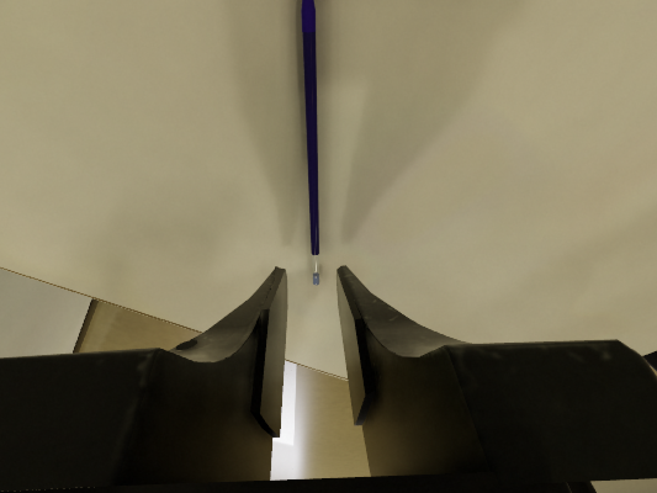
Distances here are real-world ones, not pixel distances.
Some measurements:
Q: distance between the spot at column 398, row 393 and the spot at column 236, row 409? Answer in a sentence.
The vector from the spot at column 398, row 393 to the spot at column 236, row 409 has a length of 33 millimeters.
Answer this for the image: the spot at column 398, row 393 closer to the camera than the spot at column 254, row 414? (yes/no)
Yes
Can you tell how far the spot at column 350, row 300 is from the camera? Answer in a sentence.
The estimated depth of the spot at column 350, row 300 from the camera is 102 millimeters.
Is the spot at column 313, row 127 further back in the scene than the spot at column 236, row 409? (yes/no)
Yes
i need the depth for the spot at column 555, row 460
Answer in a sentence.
The spot at column 555, row 460 lies at roughly 28 millimeters from the camera.
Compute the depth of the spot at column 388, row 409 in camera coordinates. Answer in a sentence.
The camera is separated from the spot at column 388, row 409 by 67 millimeters.
